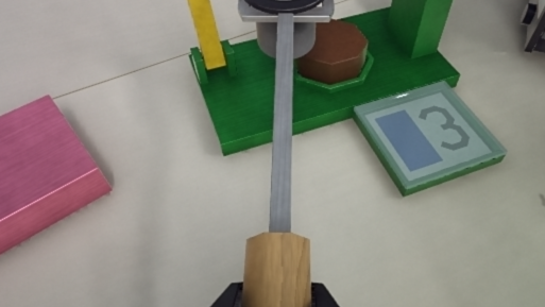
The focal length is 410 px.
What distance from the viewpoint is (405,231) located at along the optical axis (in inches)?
8.15

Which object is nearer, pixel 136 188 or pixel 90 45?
pixel 136 188

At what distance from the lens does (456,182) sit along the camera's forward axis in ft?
0.733

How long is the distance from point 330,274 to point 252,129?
0.092m

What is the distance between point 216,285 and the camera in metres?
0.196

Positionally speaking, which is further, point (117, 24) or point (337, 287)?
point (117, 24)

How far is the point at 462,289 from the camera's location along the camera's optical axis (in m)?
0.187

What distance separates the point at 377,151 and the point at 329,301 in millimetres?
136

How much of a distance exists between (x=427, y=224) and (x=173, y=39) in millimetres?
221

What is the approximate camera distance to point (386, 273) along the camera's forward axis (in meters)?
0.194

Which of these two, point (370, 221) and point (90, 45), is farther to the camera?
point (90, 45)

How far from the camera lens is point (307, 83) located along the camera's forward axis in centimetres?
25.6

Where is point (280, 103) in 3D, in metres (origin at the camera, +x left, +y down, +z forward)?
(-0.004, -0.019, 0.161)

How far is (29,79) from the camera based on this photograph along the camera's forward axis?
0.294 m

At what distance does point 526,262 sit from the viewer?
193 millimetres

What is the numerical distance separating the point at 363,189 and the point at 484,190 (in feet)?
0.217

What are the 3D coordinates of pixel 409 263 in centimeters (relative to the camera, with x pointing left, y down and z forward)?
(-6.7, 5.4, 19.6)
